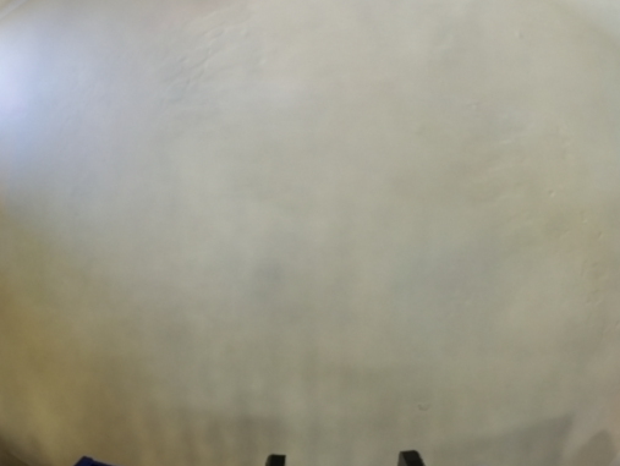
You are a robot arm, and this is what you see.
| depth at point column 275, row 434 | 304 millimetres. |
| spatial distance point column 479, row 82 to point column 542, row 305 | 215 millimetres. |
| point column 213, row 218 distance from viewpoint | 306 millimetres. |
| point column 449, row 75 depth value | 272 millimetres. |
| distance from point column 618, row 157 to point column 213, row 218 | 417 millimetres. |
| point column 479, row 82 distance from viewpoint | 268 millimetres. |
